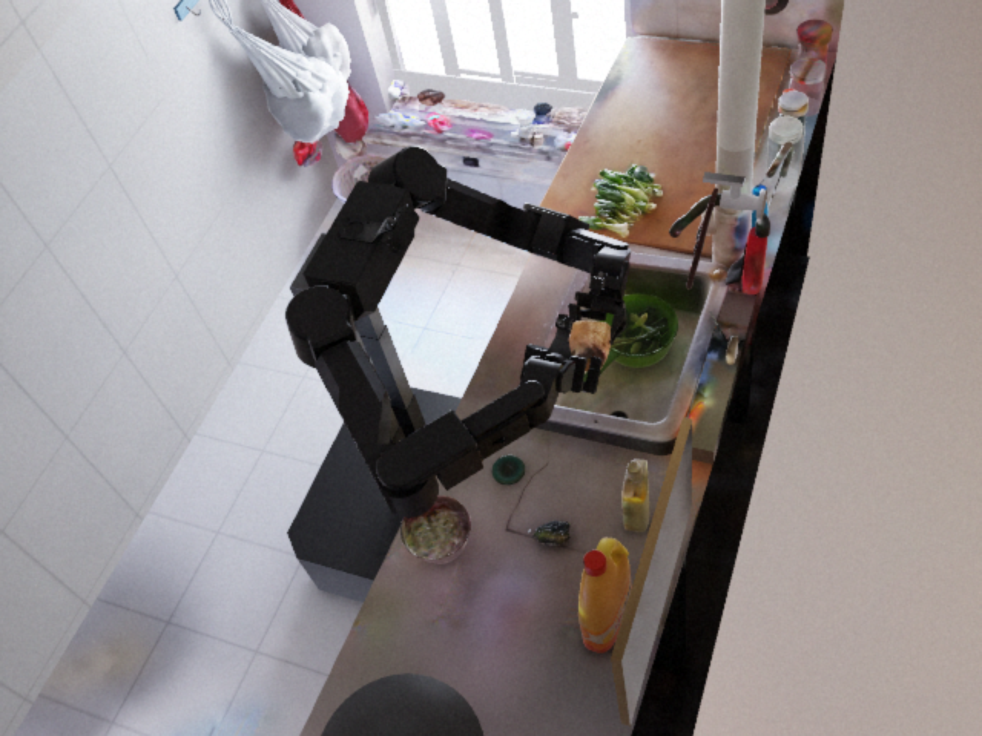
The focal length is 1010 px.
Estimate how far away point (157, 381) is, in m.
3.09
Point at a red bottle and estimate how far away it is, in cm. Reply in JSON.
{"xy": [754, 267], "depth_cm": 216.6}
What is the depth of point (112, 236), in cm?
278.2
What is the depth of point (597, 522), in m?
2.01
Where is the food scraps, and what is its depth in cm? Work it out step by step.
Location: (447, 528)
Opposite edges: (411, 548), (464, 514)
Size in the image = √((464 - 411)² + (548 - 514)²) = 63 px
Physical size ≈ 12.4 cm
Distance = focal length · physical size / size in the image = 1010 · 12.4 / 63 = 198.8 cm
